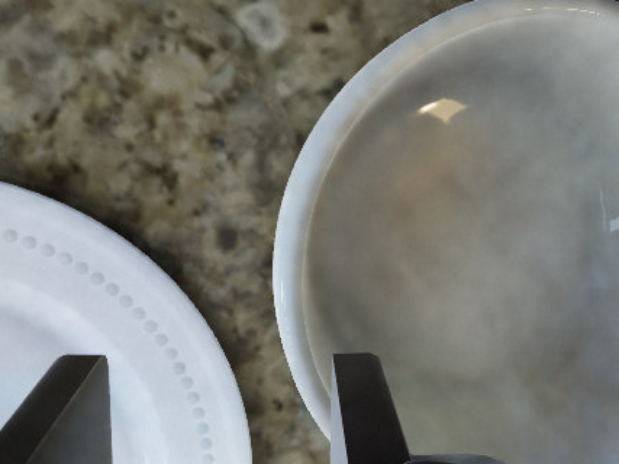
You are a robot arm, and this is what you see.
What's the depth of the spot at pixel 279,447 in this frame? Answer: ~23.5 centimetres
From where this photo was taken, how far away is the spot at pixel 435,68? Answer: ~19.5 centimetres
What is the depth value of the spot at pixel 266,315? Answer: ~22.6 centimetres
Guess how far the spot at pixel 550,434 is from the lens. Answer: ~20.8 centimetres
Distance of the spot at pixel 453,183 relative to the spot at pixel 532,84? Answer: ~3.7 centimetres
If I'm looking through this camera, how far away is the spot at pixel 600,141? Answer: ~21.6 centimetres
